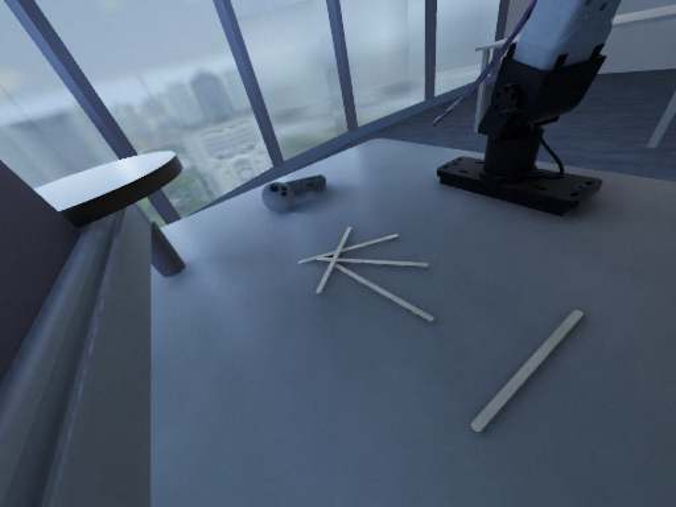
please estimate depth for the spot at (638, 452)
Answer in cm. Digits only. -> 14.4
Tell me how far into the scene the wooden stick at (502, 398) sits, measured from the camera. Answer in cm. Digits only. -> 17.5
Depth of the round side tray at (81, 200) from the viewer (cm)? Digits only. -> 20.2
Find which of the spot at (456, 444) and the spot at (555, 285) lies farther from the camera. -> spot at (555, 285)
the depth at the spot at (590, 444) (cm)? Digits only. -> 15.0
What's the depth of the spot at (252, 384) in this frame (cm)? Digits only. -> 22.2
